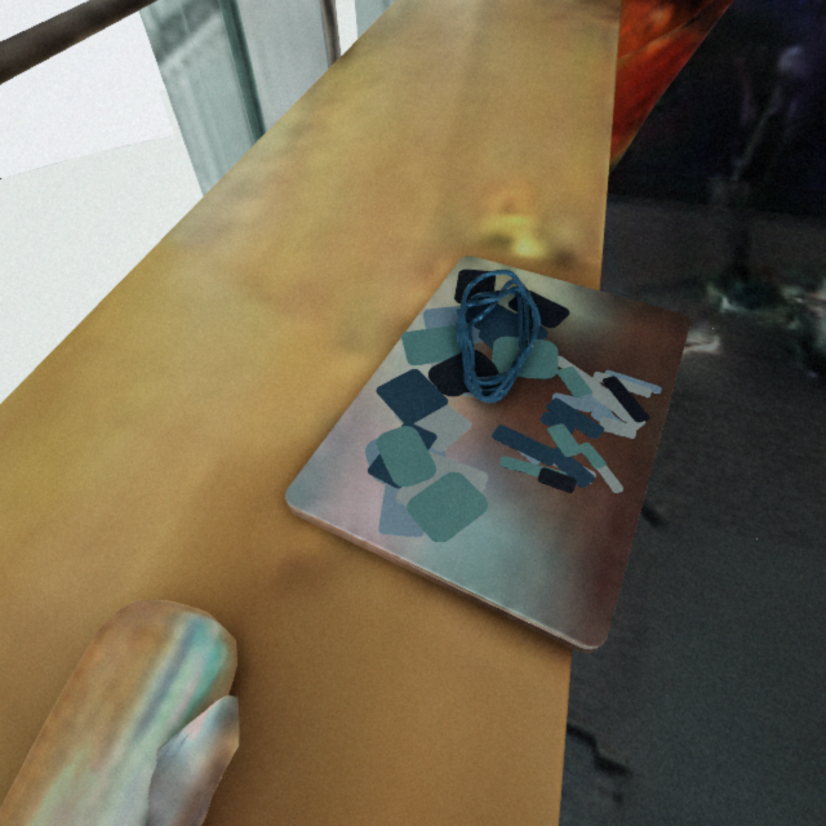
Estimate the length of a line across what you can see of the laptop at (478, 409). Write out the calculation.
Real span ≈ 21.7 cm
Opposite edges: (382, 363), (646, 490)
Span in pixels = √((646 − 382)² + (490 − 363)²) = 293 px
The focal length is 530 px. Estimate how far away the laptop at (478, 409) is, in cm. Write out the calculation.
Distance from the camera = focal length × real span ÷ span in pixels = 530 × 21.7 ÷ 293 = 39.3 cm
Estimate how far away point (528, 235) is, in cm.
56.6
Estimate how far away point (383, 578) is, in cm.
33.3
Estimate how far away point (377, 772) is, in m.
0.270
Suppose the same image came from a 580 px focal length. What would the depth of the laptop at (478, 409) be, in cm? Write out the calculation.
Distance from the camera = focal length × real span ÷ span in pixels = 580 × 21.7 ÷ 293 = 43.0 cm
